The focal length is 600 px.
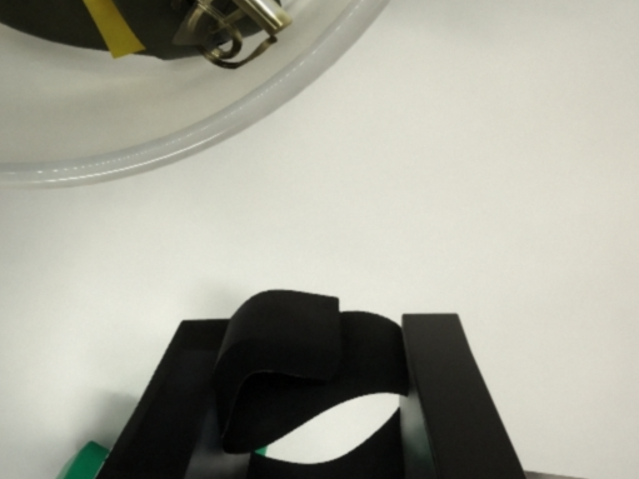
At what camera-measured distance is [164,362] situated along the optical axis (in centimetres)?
6.6

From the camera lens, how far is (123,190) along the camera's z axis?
0.158 m

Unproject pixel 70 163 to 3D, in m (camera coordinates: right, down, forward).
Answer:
(-0.031, -0.009, 0.076)

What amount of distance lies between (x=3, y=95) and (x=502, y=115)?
0.354ft

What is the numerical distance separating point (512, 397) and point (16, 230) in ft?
0.479

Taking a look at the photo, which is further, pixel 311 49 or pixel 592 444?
pixel 592 444

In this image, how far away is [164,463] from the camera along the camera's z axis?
50mm

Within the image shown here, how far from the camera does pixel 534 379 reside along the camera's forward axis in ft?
0.565

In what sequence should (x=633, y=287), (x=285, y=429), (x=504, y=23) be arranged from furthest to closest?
(x=633, y=287)
(x=504, y=23)
(x=285, y=429)

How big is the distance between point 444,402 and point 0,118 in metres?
0.073

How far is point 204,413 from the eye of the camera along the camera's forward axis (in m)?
0.056

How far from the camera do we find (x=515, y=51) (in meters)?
0.142

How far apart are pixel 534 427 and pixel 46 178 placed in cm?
15.6

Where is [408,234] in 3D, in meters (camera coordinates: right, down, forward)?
(0.024, -0.001, 0.159)

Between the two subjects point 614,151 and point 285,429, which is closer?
point 285,429

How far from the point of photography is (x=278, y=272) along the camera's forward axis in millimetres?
164

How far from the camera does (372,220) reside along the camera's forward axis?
0.158 meters
